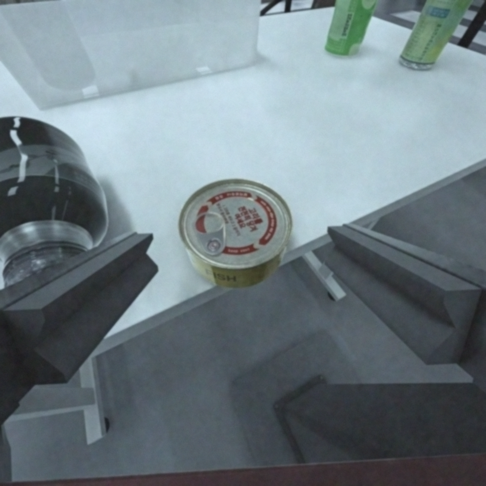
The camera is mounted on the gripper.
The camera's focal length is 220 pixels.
For the TCP to reach the food can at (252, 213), what translation is needed in the TCP frame (millimeters)?
=> Right 9 mm, then up 9 mm, then forward 35 mm
For the TCP to reach the spot at (390, 193), what translation is needed in the TCP frame (millimeters)?
=> Right 142 mm, then up 18 mm, then forward 89 mm
For the TCP to reach the spot at (170, 107), what translation is needed in the TCP frame (millimeters)?
=> Left 87 mm, then up 120 mm, then forward 212 mm
For the TCP to reach the spot at (178, 127), what translation is needed in the TCP frame (millimeters)?
=> Left 71 mm, then up 89 mm, then forward 176 mm
